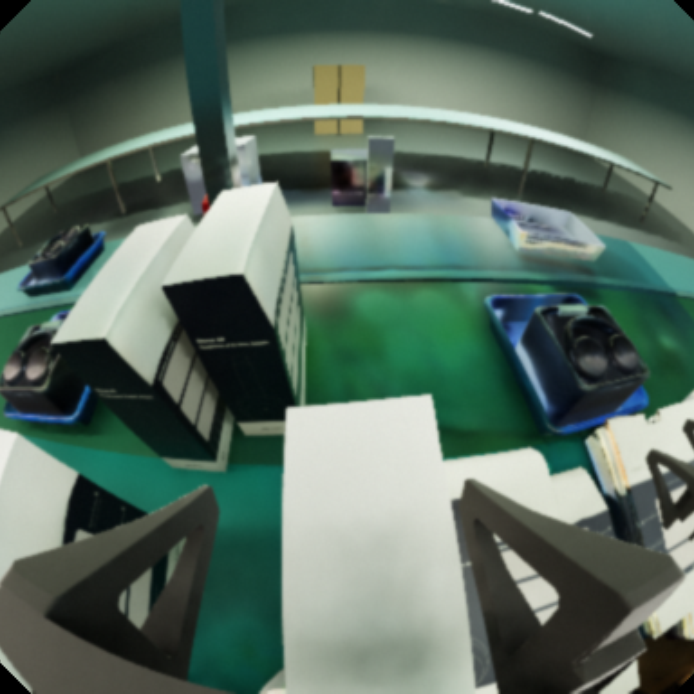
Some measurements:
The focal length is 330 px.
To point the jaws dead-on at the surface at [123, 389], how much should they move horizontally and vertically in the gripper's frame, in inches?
8.9 inches left; 1.6 inches down.
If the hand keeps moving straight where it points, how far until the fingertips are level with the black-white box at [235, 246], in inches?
9.1 inches.
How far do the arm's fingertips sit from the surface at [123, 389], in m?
0.287 meters.
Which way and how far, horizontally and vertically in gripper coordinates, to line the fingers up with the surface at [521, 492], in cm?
24.6 centimeters right; 22.5 centimeters down.
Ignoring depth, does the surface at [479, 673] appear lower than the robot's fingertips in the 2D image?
Yes.
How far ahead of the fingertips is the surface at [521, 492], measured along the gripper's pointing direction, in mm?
215 millimeters.
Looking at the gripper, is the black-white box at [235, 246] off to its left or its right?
Left.
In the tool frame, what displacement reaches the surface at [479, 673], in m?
0.151 meters right; 0.339 meters down; 0.009 meters forward.
